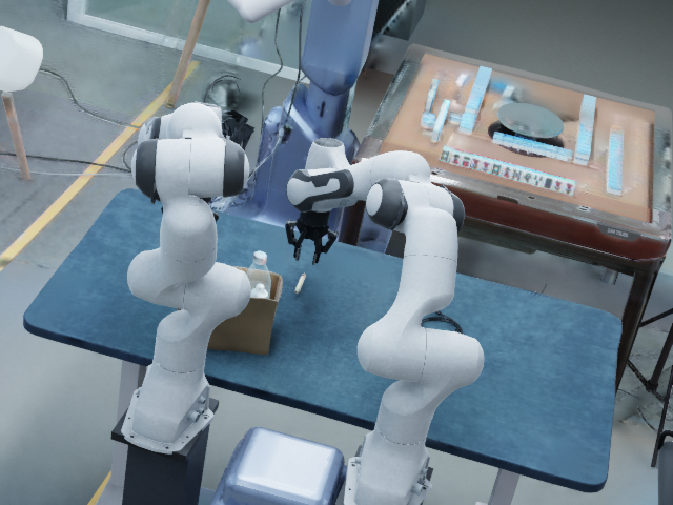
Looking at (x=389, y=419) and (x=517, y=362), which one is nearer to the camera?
(x=389, y=419)

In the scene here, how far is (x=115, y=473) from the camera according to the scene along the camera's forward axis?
3663 mm

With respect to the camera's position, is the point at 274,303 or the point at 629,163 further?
the point at 629,163

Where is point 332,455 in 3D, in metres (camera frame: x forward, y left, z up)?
(2.815, 0.008, -0.436)

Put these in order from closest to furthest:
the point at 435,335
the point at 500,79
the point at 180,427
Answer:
1. the point at 435,335
2. the point at 180,427
3. the point at 500,79

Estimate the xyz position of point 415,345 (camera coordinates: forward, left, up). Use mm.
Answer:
(2582, -157, -184)

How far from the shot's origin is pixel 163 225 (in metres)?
2.47

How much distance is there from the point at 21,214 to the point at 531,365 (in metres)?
2.31

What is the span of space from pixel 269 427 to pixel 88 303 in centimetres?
105.3

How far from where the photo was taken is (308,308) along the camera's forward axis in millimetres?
3306

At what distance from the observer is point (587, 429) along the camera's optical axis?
308.4cm

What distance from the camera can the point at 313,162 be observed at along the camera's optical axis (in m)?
3.14

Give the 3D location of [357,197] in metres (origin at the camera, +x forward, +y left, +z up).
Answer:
(2.916, -0.046, 0.123)

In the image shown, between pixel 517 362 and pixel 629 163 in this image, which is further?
pixel 629 163

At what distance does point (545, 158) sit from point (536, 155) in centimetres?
2.9

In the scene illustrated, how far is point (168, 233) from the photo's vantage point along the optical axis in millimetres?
2457

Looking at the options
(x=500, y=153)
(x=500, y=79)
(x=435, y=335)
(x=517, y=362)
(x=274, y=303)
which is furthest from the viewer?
(x=500, y=79)

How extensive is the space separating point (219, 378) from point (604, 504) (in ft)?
5.11

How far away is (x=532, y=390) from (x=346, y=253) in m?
0.68

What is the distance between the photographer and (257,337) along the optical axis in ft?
10.12

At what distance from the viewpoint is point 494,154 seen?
420.6 cm

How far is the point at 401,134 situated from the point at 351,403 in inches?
55.56

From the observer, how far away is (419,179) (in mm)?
2786
